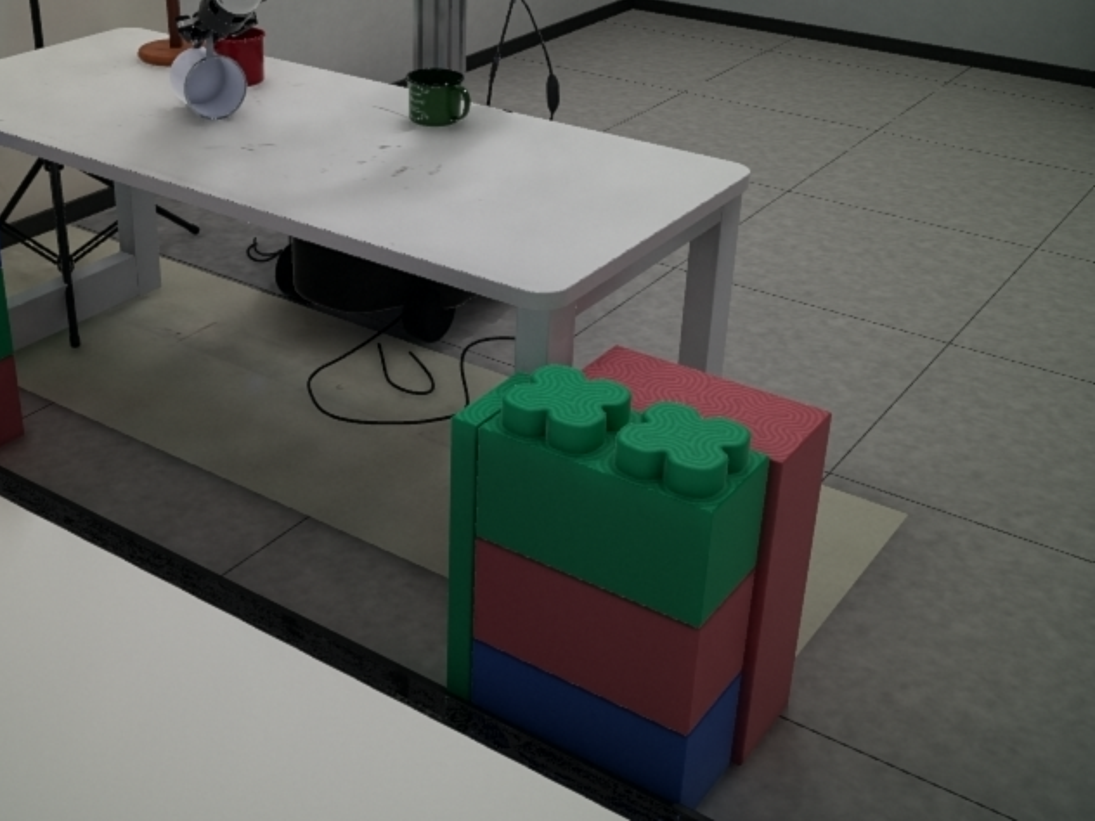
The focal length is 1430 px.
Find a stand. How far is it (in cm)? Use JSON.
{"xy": [66, 267], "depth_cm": 291.3}
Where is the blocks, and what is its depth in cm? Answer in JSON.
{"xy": [602, 579], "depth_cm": 164.1}
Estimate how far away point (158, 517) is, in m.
2.32
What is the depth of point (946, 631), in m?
2.08
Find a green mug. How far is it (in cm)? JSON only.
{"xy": [444, 89], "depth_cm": 230.8}
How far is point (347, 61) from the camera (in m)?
4.17
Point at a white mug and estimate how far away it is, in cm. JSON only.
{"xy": [219, 85], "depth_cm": 244.3}
